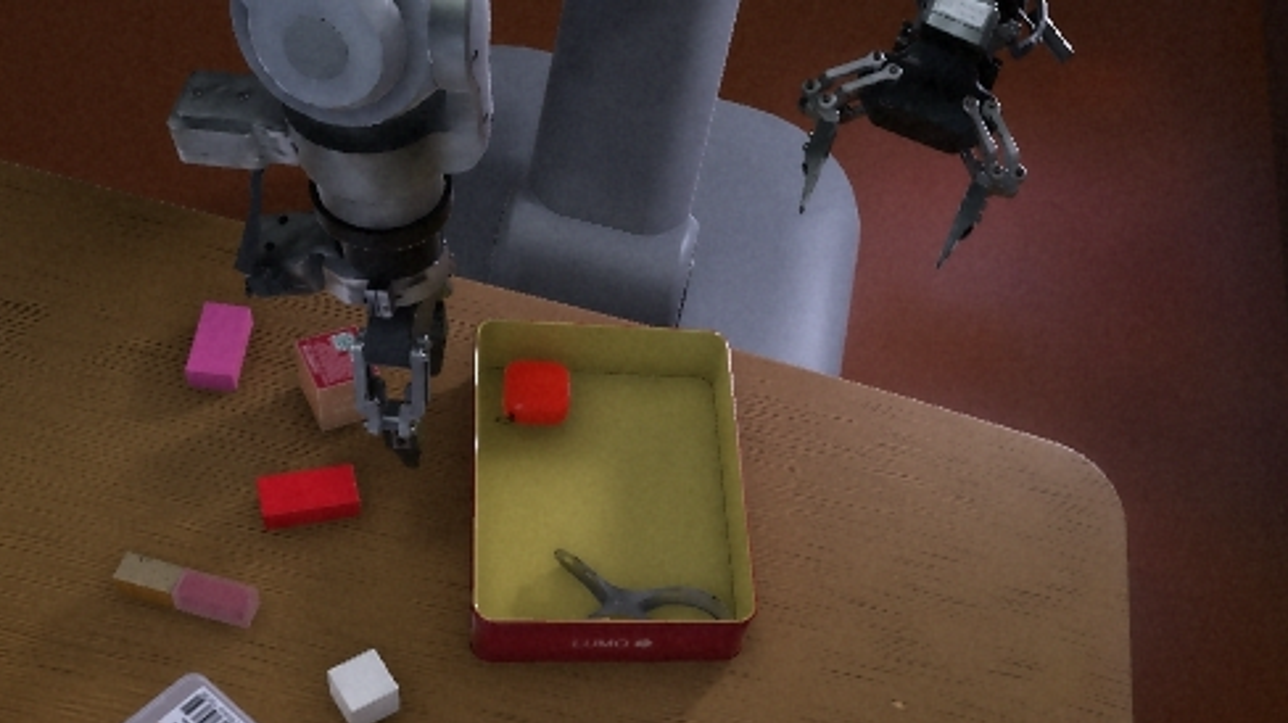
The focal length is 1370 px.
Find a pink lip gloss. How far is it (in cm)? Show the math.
Location: (209, 595)
Edges: (116, 570), (258, 609)
Size in pixels = sqrt((258 - 116)^2 + (609 - 570)^2) = 147 px
Real size: about 8.5 cm
Distance = focal length * real size / size in pixels = 1370 * 8.5 / 147 = 79.2 cm
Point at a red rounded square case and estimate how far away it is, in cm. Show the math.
Location: (523, 405)
Edges: (504, 393), (570, 393)
Size in pixels = 570 - 504 = 66 px
Real size: about 4.6 cm
Distance = focal length * real size / size in pixels = 1370 * 4.6 / 66 = 95.5 cm
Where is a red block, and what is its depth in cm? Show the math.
Location: (323, 492)
Edges: (261, 504), (355, 489)
Size in pixels = sqrt((355 - 261)^2 + (504 - 489)^2) = 95 px
Real size: about 5.8 cm
Distance = focal length * real size / size in pixels = 1370 * 5.8 / 95 = 83.6 cm
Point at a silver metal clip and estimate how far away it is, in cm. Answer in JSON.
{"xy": [624, 610], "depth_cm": 88.5}
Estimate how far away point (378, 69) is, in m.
0.574
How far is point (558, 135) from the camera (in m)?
1.364
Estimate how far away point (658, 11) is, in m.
1.335
